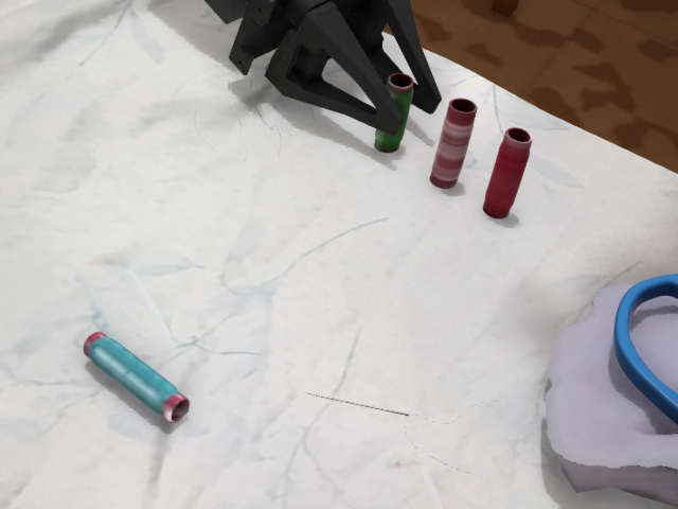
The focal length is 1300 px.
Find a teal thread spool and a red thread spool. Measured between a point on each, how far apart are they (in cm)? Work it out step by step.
Teal thread spool: at (161, 403), depth ≈ 59.8 cm
Red thread spool: at (495, 207), depth ≈ 72.8 cm
Offset across the image ≈ 19.3 cm
Depth offset = 72.8 − 59.8 = 13.0 cm
Total distance = √(offset across the image² + depth offset²) = √(19.3² + 13.0²) = 23.3 cm
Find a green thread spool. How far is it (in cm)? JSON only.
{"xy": [395, 87], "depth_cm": 72.4}
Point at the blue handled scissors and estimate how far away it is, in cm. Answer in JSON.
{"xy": [620, 333], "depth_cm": 61.5}
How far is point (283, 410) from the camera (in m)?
0.62
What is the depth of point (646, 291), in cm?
64.0
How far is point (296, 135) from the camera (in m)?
0.76
